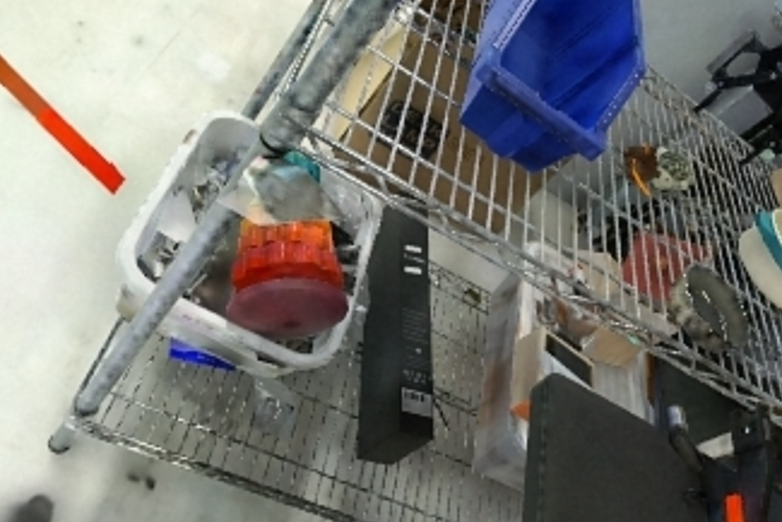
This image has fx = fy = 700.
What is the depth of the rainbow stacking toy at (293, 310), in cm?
87.2
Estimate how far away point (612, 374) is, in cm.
129.5
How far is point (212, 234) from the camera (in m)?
0.620
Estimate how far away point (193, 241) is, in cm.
63.3
